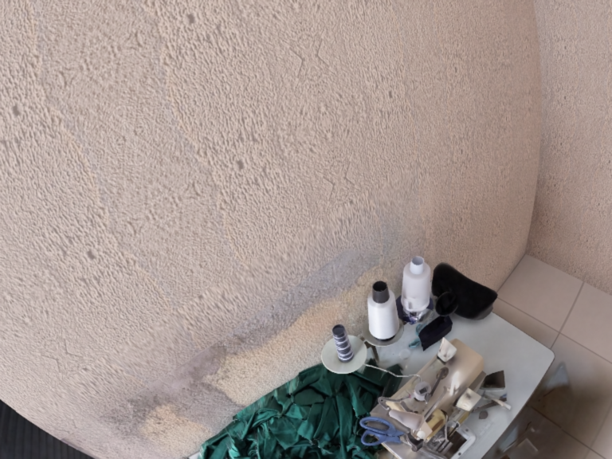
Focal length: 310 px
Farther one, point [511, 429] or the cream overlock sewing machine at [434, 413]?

point [511, 429]

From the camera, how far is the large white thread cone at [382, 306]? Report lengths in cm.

70.8

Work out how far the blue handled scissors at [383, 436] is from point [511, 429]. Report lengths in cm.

102.2

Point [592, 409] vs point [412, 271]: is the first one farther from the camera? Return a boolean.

True

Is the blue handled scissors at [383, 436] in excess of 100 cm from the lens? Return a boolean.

False

